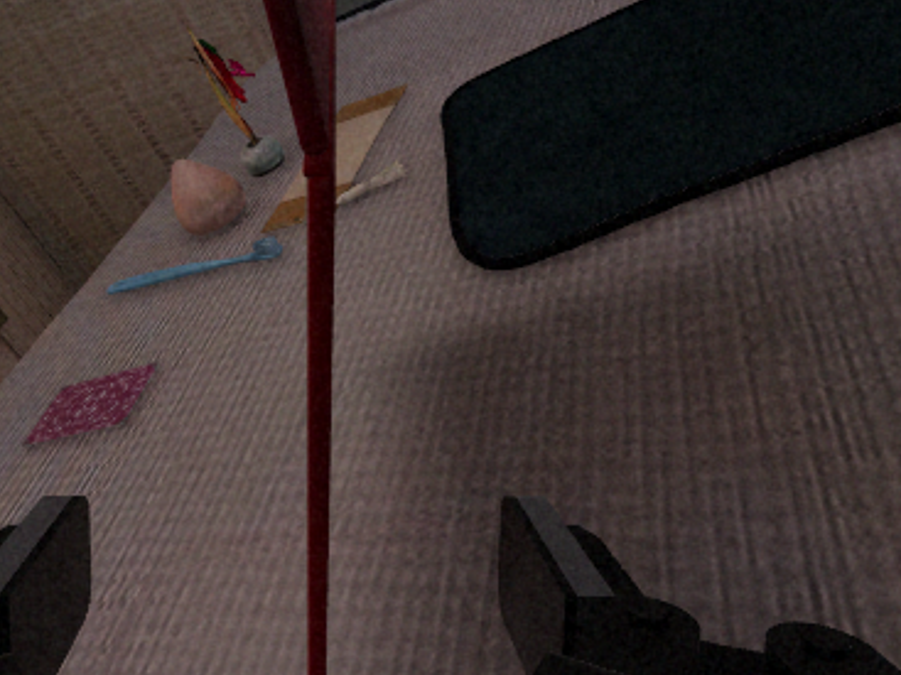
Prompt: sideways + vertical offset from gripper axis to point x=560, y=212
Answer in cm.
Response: 14.1 cm to the right / 4.0 cm up

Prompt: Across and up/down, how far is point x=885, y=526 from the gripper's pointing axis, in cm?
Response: 17.5 cm to the right / 4.2 cm down

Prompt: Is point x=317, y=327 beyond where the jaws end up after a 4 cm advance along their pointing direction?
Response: Nope

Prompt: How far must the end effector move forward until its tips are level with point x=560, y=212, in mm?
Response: 329 mm

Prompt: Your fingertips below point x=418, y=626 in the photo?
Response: Nope

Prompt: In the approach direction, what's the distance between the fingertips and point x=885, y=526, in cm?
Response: 9.9 cm

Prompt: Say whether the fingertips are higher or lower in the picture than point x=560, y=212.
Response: Lower

